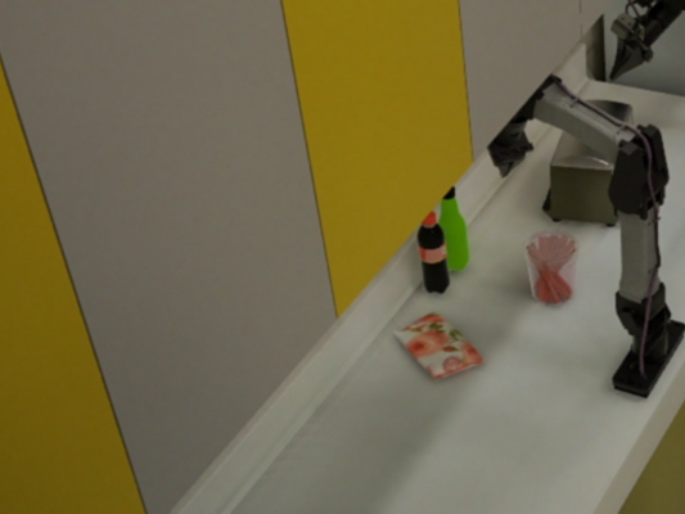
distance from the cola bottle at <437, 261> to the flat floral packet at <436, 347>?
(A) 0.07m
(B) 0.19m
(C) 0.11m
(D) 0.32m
B
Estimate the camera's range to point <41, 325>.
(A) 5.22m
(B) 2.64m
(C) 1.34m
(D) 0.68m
C
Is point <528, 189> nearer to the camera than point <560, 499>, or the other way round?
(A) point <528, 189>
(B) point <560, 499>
B
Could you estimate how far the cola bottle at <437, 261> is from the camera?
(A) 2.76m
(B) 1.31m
A
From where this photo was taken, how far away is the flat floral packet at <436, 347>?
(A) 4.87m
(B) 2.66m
B
